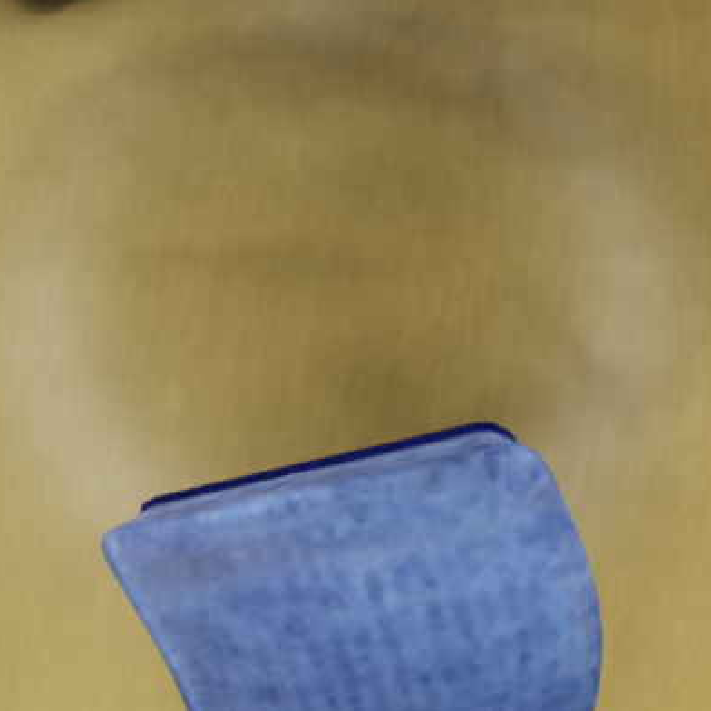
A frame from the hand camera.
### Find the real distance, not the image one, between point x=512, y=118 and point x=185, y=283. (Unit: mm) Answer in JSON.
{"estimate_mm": 129}

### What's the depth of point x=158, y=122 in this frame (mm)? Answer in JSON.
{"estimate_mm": 176}

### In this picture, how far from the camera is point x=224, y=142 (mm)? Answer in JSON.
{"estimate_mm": 174}

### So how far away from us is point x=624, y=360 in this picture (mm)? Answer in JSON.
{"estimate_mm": 163}

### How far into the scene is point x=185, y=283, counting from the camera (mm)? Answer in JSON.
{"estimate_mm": 170}

